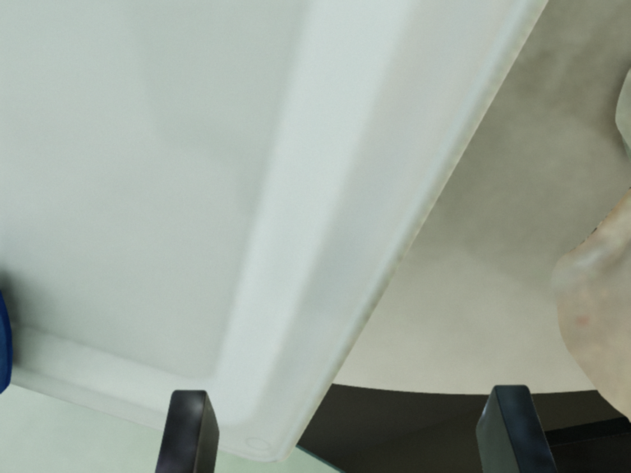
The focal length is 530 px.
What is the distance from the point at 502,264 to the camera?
34.1 cm

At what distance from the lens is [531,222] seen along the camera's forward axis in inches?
12.39

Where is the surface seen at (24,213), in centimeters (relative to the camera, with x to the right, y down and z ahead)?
(-9.1, -0.7, 16.5)

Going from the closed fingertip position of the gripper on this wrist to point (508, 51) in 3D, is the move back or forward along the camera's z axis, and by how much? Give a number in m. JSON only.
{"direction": "back", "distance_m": 0.027}

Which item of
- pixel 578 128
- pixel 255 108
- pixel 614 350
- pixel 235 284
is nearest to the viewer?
pixel 255 108

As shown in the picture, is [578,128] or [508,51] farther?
[578,128]

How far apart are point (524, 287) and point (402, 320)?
0.093 metres

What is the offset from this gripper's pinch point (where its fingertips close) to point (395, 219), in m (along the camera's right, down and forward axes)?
(0.012, -0.038, 0.005)

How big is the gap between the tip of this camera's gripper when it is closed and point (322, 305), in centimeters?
3.5

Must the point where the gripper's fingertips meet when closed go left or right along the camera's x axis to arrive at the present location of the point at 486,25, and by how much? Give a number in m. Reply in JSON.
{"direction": "right", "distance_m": 0.023}

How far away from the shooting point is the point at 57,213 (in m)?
0.162

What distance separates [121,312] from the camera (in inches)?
7.53

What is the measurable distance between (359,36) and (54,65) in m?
0.075

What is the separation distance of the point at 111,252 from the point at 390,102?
107mm

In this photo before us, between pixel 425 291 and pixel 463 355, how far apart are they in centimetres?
7.8

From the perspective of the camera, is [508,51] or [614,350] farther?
[614,350]

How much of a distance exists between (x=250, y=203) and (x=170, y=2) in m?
0.053

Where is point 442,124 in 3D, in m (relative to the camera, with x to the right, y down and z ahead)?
(0.026, -0.023, 0.107)

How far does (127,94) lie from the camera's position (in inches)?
5.02

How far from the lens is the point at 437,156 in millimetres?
112

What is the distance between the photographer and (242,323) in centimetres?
17.7

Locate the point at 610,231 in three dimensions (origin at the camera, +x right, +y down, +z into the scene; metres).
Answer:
(0.114, -0.002, 0.204)

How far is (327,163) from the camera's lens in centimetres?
12.2

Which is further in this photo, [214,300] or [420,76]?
[214,300]

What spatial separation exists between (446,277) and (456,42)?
0.912 feet

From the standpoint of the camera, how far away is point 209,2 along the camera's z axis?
10.8cm

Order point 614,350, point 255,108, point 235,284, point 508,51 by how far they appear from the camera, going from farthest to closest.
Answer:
1. point 614,350
2. point 235,284
3. point 255,108
4. point 508,51
